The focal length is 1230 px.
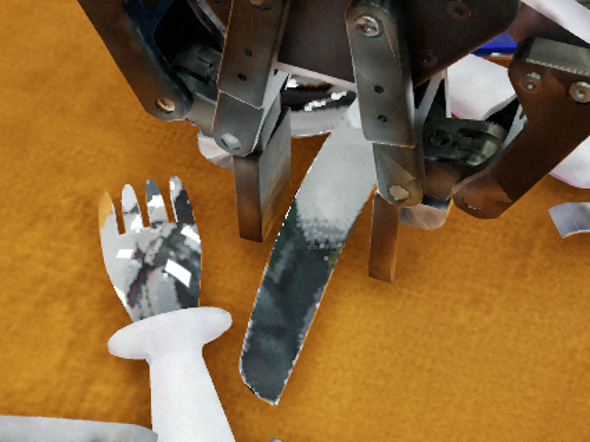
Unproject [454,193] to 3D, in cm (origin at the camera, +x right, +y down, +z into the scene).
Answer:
(3.9, -0.7, 29.7)

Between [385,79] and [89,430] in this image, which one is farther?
[89,430]

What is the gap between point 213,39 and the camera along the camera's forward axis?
32.3cm

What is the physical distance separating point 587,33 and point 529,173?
37 mm

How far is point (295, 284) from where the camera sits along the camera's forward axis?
328 millimetres

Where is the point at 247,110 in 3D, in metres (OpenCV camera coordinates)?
(-0.012, -0.027, 0.304)

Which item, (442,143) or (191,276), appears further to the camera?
(191,276)

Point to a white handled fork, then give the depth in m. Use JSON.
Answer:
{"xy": [157, 284], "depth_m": 0.330}

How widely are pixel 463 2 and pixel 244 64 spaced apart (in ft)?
0.186

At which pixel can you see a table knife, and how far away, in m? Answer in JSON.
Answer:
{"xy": [263, 362], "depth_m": 0.314}

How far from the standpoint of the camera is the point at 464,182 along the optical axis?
293 millimetres

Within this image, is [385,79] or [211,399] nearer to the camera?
[385,79]

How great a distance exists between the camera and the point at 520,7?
0.258 meters

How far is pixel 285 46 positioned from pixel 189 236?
0.246 ft

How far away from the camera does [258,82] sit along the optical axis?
0.944 ft

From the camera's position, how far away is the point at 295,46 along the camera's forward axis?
28.3 centimetres

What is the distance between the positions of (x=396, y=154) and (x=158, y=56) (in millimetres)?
64

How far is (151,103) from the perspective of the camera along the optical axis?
316 mm

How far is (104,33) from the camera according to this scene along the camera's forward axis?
0.302 meters
